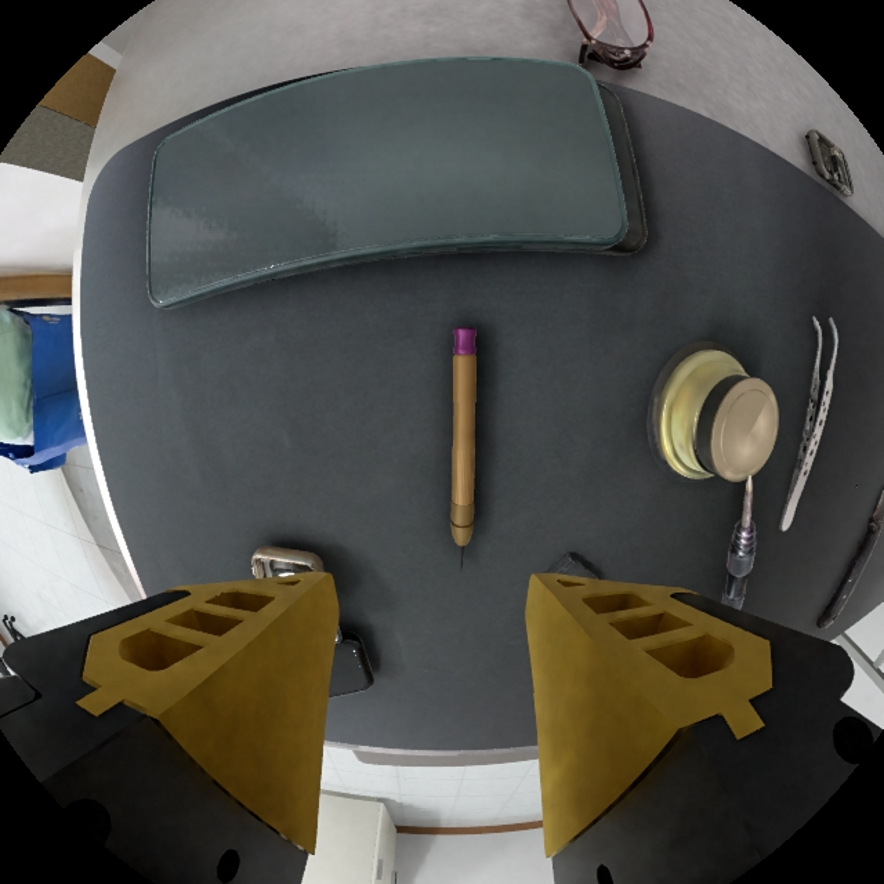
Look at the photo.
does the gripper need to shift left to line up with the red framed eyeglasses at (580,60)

No.

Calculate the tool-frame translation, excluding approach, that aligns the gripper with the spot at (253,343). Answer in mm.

Aligning the claw with the spot at (253,343) in the gripper's frame takes 70 mm to the left and 58 mm up.

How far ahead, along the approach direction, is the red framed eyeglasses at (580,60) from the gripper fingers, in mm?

59 mm.

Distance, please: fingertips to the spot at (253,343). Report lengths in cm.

Approximately 11.0 cm.

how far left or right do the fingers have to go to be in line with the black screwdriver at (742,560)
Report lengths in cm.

Something like 13.8 cm to the right.

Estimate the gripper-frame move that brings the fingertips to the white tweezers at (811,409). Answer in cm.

Move the gripper 20.5 cm to the right, 3.8 cm up and 5.7 cm forward.

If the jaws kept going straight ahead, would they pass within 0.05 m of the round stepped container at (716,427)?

No.

